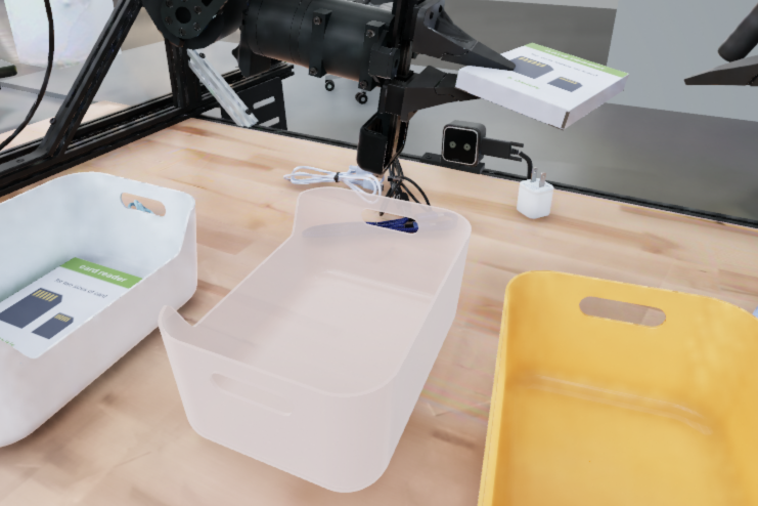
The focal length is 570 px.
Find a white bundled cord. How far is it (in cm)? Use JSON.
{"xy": [346, 179], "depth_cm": 63.4}
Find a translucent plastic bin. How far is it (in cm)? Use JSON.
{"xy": [356, 369], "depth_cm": 38.4}
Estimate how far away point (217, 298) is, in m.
0.457
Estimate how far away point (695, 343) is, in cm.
33.7
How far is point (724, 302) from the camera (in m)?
0.323
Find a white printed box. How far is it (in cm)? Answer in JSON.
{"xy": [578, 82], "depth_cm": 39.2}
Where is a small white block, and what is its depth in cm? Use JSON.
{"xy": [535, 195], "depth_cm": 56.6}
